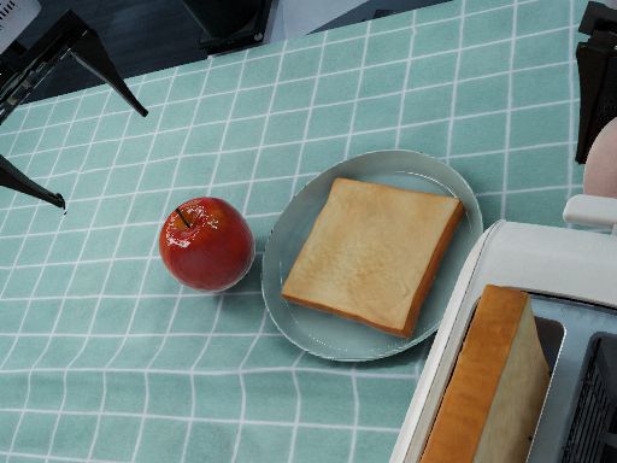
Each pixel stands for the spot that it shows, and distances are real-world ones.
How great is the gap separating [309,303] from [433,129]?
185 mm

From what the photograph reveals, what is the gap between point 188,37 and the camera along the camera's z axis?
218.5cm

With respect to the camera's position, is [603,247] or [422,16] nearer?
[603,247]

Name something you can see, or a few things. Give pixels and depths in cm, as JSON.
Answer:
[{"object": "red apple", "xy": [223, 245], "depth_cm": 55.6}, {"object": "toasted bread", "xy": [364, 245], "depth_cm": 53.9}]

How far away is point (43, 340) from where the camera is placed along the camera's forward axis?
68.0 cm

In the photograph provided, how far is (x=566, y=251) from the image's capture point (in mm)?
314

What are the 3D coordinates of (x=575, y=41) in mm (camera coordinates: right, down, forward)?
(217, -154, 573)

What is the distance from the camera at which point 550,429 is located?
284mm

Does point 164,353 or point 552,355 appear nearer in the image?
point 552,355

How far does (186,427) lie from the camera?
0.557 meters

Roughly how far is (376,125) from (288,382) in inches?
9.55

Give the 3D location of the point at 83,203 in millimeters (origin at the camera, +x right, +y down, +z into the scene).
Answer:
(-241, -30, 758)

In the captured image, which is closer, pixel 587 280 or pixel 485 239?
pixel 587 280

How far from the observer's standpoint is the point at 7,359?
684 millimetres

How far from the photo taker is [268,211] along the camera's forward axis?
0.635 meters

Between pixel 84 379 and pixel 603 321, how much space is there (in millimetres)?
462

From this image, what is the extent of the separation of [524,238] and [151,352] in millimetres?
377

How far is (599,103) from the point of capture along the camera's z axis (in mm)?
423
